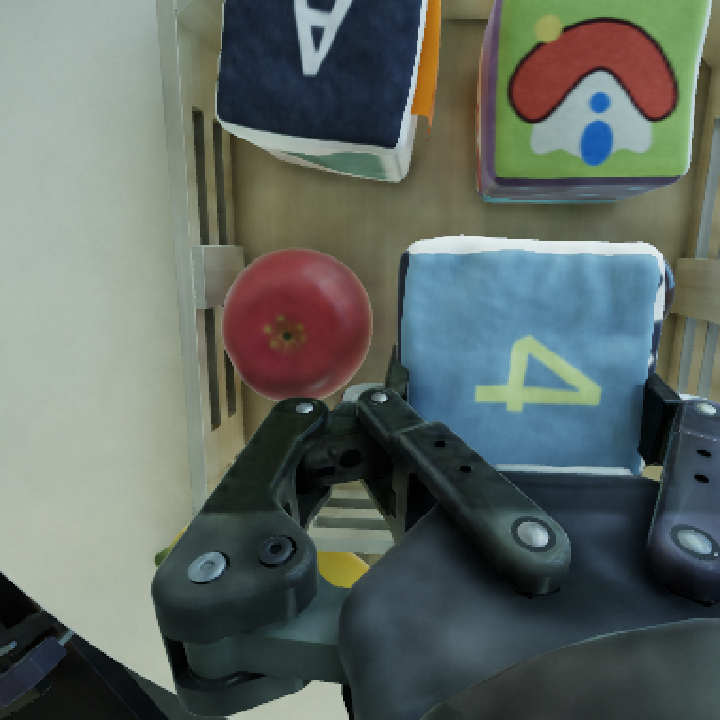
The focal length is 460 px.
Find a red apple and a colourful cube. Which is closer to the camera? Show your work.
Red apple: at (293, 349), depth ≈ 20.8 cm
Colourful cube: at (600, 121), depth ≈ 17.6 cm
Compare the depths: 17.6 < 20.8
Answer: colourful cube
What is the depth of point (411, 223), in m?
0.27
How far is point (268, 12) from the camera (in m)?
0.17
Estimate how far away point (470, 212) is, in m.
0.26
